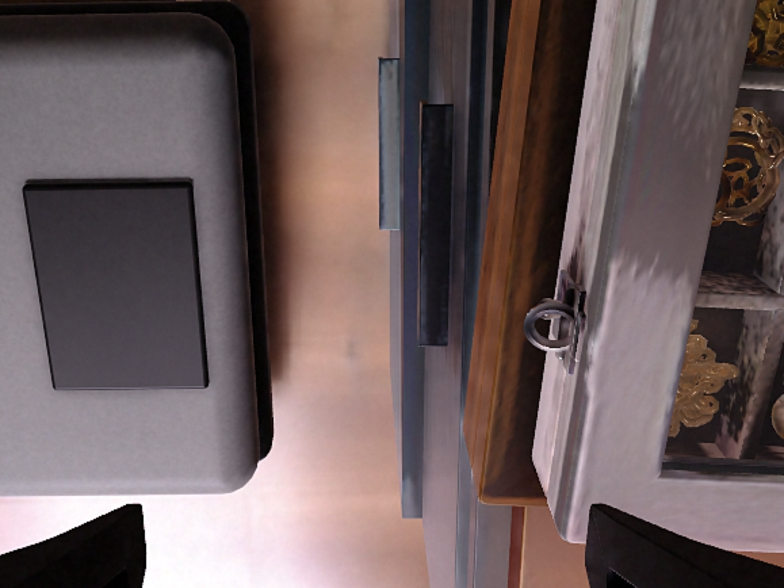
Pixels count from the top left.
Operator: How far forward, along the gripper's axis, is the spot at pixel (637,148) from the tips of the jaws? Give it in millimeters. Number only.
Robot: 34
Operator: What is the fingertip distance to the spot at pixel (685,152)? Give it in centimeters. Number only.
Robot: 10.3
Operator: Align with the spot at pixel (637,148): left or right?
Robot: right
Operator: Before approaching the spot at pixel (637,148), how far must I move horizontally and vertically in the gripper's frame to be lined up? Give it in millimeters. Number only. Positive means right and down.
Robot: [57, -71]
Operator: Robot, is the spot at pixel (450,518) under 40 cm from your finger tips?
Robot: Yes.
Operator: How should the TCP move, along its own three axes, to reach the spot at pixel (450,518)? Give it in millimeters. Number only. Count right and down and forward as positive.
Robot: [42, 121, 194]
